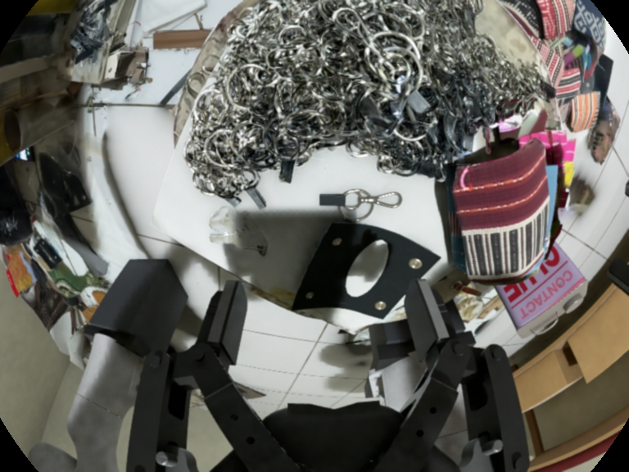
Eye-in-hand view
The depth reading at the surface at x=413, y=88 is 102 millimeters.
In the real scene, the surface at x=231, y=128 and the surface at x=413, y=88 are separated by 116 millimeters, point to point.
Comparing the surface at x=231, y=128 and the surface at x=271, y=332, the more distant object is the surface at x=271, y=332.
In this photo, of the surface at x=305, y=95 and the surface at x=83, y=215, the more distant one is the surface at x=83, y=215.
